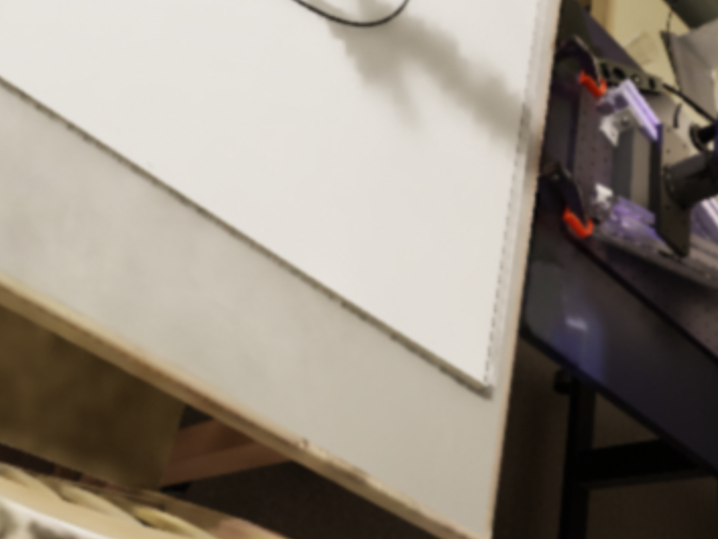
distance camera the point at (501, 430)
Measure in centimeters. A rough figure will do. -> 82
How far does the camera sit from the point at (442, 523) in centimeters? A rough figure will do. -> 73
Which one is deeper in the image, the point at (594, 499) or the point at (674, 397)? -> point at (594, 499)
In this image, is the point at (674, 369) over 200 centimeters away from the camera? -> no
How long would a straight line from the point at (452, 348) to the point at (442, 523) be in centimeters? A rough figure will do. -> 16
Where along the depth axis is the point at (452, 348), counting from the camera in centimeters? A rough figure will do. -> 79
Let me know the depth of the point at (405, 157). Measure in centimeters. A rough figure will do. -> 83
